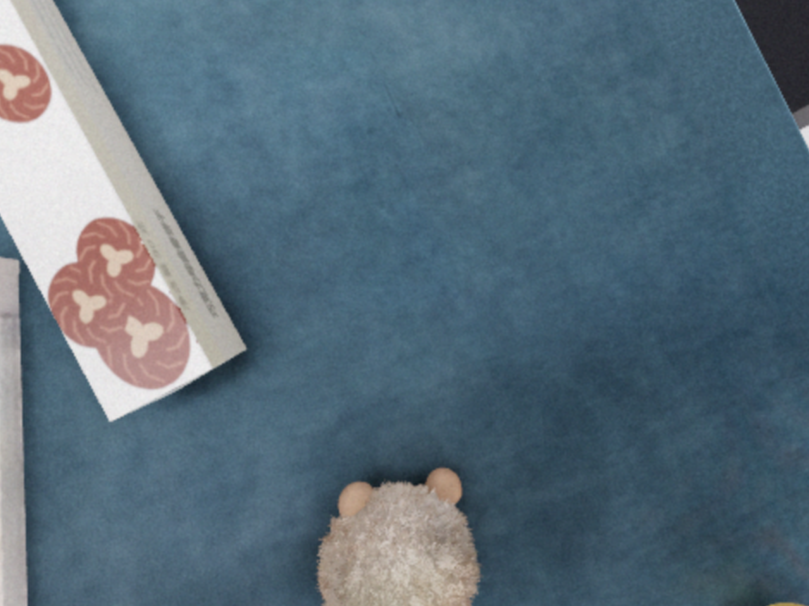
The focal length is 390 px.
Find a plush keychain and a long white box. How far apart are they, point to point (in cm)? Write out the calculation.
Plush keychain: pixel (379, 560), depth ~ 14.4 cm
Long white box: pixel (0, 40), depth ~ 15.7 cm
Difference in the image plane ~ 25.5 cm
Depth difference = 15.7 - 14.4 = 1.3 cm
Straight-line distance = sqrt(difference in the image plane**2 + depth difference**2) = sqrt(25.5**2 + 1.3**2) = 25.5 cm
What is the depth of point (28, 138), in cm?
15.4
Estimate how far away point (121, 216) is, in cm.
15.4
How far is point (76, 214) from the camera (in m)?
0.152
